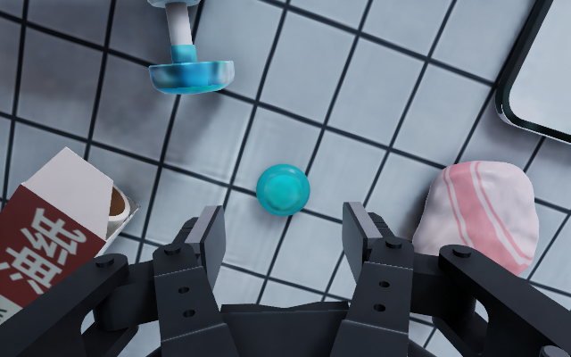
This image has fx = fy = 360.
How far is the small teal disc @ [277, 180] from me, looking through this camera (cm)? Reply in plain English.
The estimated depth of the small teal disc @ [277, 180] from the camera is 18.8 centimetres.
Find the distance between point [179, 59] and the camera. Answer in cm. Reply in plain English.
Point [179, 59] is at a depth of 14.5 centimetres.
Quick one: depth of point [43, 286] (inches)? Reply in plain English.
Point [43, 286] has a depth from the camera of 6.5 inches.
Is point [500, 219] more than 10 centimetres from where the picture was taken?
yes
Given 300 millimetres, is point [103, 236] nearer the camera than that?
yes
